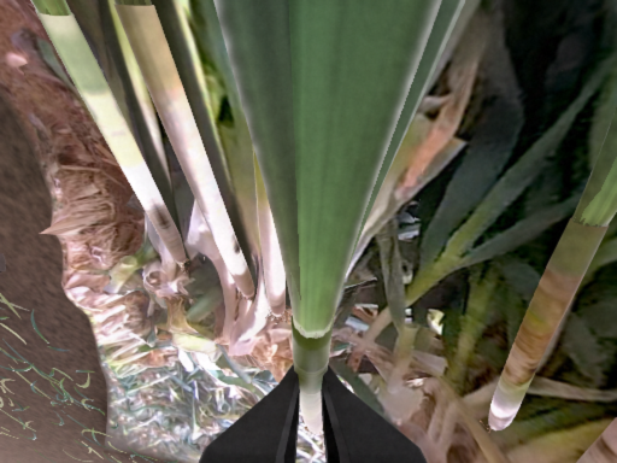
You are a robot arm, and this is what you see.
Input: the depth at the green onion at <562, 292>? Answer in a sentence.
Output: It's 0.152 m away.
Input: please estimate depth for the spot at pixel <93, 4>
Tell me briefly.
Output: 0.151 m or so.
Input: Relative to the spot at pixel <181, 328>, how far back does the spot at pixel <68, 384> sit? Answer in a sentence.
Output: Depth difference is 0.917 m.
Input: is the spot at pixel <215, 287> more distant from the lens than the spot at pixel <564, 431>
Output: Yes
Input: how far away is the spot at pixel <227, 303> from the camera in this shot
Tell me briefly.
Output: 0.327 m.
